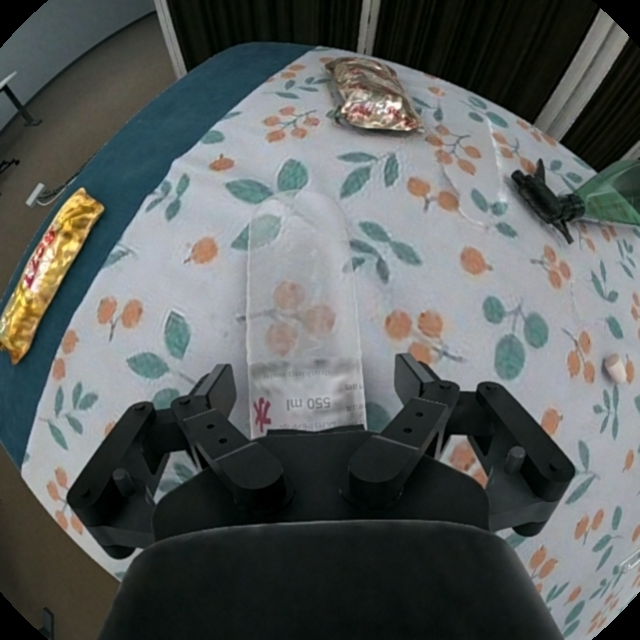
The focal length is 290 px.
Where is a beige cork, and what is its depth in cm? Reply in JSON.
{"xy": [615, 373], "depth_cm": 16.9}
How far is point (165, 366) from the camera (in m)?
0.186
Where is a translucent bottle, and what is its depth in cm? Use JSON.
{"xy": [304, 302], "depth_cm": 13.1}
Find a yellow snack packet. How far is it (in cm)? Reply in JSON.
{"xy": [20, 310], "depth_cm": 17.2}
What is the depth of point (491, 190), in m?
0.233
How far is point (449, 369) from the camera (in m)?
0.187
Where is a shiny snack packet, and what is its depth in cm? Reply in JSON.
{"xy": [371, 93], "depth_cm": 22.7}
